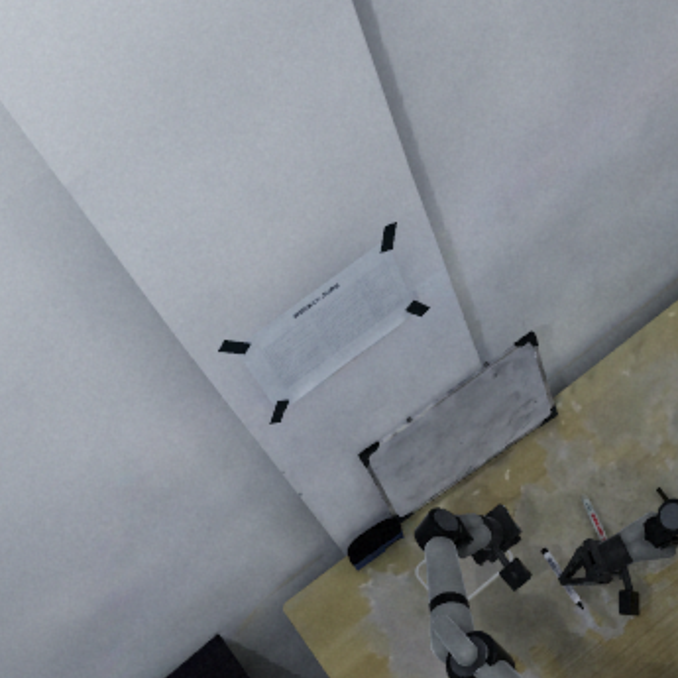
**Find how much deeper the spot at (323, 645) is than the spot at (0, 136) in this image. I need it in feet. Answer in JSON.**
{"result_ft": 3.3}

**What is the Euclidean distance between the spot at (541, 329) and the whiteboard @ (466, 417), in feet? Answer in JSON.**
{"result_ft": 0.8}

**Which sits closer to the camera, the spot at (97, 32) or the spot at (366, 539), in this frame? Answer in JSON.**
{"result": "spot at (97, 32)"}

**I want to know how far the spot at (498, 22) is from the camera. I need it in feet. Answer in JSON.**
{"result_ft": 5.3}

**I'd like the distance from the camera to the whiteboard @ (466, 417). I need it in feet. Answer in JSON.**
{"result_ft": 7.3}

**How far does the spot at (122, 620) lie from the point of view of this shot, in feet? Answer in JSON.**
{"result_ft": 6.9}

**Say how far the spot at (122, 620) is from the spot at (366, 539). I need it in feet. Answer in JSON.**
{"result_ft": 1.7}

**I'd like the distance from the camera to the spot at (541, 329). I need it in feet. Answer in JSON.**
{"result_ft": 7.5}

